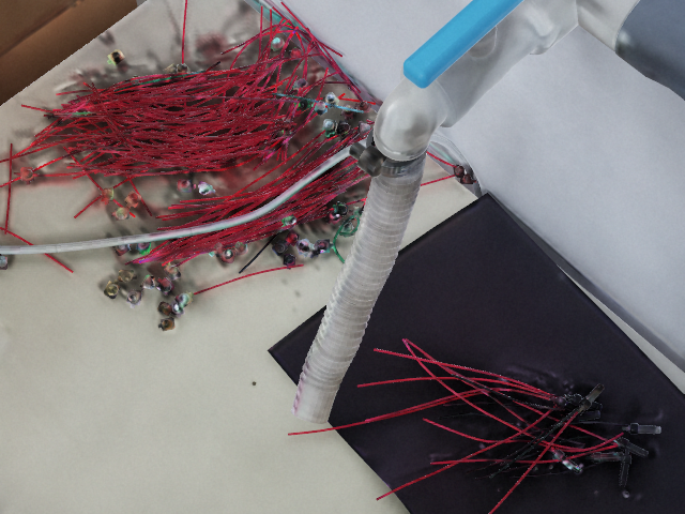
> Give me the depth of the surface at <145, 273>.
Approx. 95.8 centimetres.
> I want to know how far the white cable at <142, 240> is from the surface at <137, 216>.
Approx. 2.3 centimetres.
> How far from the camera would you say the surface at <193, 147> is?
Approx. 98.7 centimetres.
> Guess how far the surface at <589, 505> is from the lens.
Approx. 89.2 centimetres.
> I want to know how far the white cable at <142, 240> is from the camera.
Approx. 95.6 centimetres.
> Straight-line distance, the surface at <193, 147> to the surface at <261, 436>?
Approx. 17.0 centimetres.
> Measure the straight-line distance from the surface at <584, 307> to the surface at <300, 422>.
Approx. 15.9 centimetres.
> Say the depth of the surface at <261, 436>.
Approx. 91.4 centimetres.
